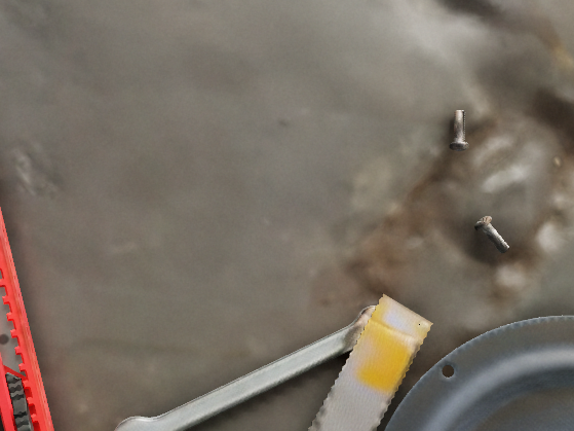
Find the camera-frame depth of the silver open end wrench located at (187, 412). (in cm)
Roughly 23.0 centimeters.
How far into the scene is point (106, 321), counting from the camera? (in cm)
Roughly 23.2 centimeters.
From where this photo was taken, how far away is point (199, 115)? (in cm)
24.2 centimeters.
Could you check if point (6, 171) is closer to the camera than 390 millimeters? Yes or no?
yes
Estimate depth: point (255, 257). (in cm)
24.1 centimeters or so.
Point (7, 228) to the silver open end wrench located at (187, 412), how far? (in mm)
~81 millimeters
